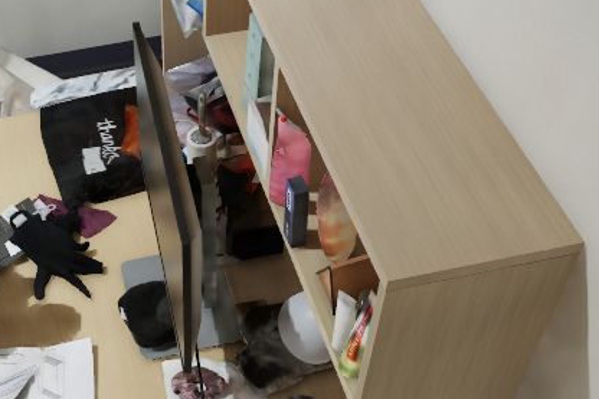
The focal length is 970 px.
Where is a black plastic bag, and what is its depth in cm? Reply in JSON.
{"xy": [104, 175], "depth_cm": 217.4}
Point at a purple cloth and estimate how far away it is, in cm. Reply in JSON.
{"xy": [85, 229], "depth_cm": 209.8}
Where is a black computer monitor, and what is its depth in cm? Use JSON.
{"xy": [190, 232], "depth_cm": 145.6}
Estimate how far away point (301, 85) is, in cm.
126.6
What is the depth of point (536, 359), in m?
1.247
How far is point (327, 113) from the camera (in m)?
1.229
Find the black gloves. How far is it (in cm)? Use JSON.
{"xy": [38, 241], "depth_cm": 202.2}
